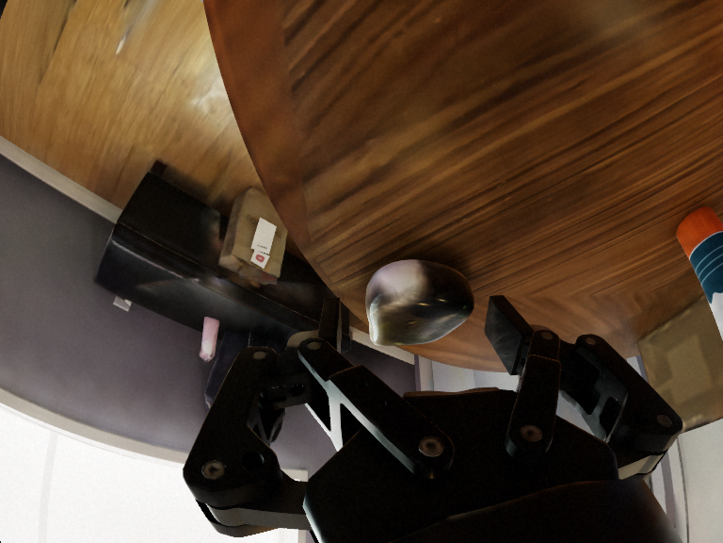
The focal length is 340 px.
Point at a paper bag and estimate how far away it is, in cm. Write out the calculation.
Pixel: (264, 225)
Opposite edges: (226, 227), (286, 242)
Size in pixels = sqrt((286 - 226)^2 + (242 - 227)^2) = 62 px
Physical size: about 25.3 cm
Distance = focal length * physical size / size in pixels = 340 * 25.3 / 62 = 138.7 cm
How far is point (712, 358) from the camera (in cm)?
17.3
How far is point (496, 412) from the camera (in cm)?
8.5
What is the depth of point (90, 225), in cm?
126.7
